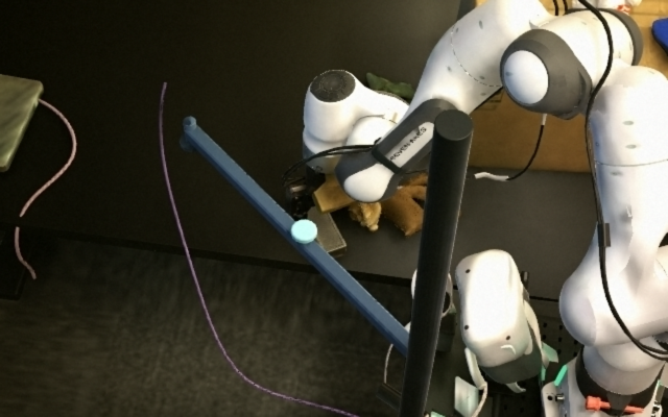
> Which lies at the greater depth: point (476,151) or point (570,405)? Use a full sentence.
When point (476,151) and point (570,405) are compared by camera distance, the farther is point (476,151).
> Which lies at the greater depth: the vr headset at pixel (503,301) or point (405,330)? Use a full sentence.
When the vr headset at pixel (503,301) and point (405,330) are compared by camera distance, the farther is the vr headset at pixel (503,301).
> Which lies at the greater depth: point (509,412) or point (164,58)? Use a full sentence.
When point (509,412) and point (164,58) are compared by camera distance, the farther is point (164,58).
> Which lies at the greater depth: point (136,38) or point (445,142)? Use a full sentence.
When point (136,38) and point (445,142) are compared by camera distance, the farther is point (136,38).
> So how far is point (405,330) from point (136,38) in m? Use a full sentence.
Taking depth into account, point (405,330) and point (136,38) are 1.19 meters apart.
